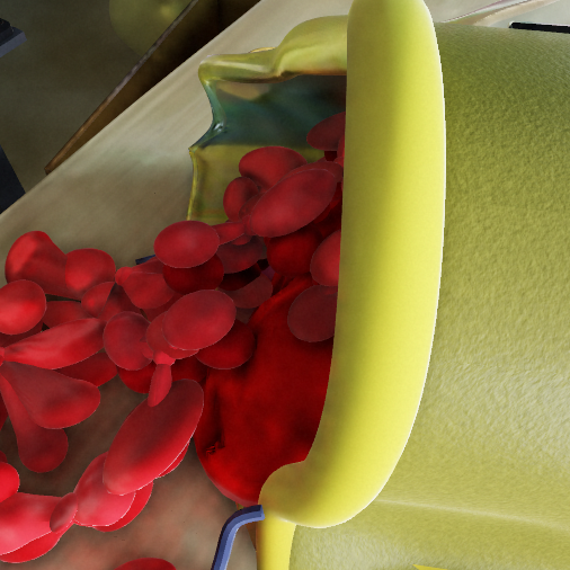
Q1. Distance of the point at (25, 456) relative to the red lobed decoration seen at (38, 532)? I need it in centimeters. Tell me briefly.
A1. Straight line: 6.2 cm.

Q2. What distance is the red lobed decoration seen at (38, 532) from the camera at? I need it in centimeters. Tell me briefly.
A2. Depth: 40.4 cm.

Q3. How far off is the red petaled decoration seen at (147, 432) from whoever took this picture? I need it in centimeters. Tell me briefly.
A3. 39.3 cm from the camera.

Q4. The point at (539, 230) — depth? I need it in centimeters. Tell me briefly.
A4. About 27.2 cm from the camera.

Q5. Need depth of the point at (25, 456) from the camera. I need it in centimeters. Tell me briefly.
A5. About 44.5 cm.

Q6. What is the distance between the camera and the point at (455, 87)? I need it in centimeters. Answer in a sentence.
A6. That's 30.2 cm.

Q7. Which is at less depth: the point at (125, 442) or the point at (76, 292)? Tell me briefly.
A7. the point at (125, 442)

